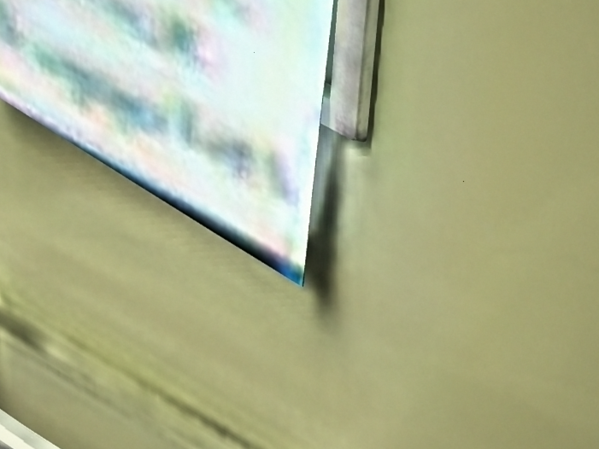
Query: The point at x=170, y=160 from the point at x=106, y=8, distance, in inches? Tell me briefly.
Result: About 1.1 inches apart.
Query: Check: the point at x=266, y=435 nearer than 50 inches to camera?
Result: Yes.
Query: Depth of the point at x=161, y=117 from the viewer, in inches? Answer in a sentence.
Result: It's roughly 21.5 inches from the lens.
